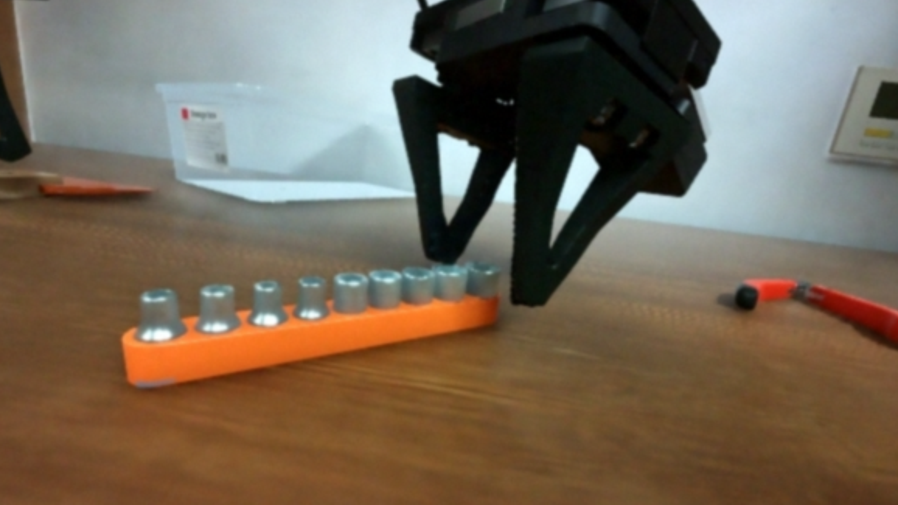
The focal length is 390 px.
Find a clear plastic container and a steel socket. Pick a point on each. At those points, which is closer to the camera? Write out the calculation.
Clear plastic container: at (229, 154), depth ≈ 36.9 cm
Steel socket: at (165, 308), depth ≈ 9.8 cm
Comparison: 9.8 < 36.9
Closer: steel socket
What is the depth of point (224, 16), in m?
0.644
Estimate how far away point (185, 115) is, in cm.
39.4
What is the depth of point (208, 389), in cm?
10.1
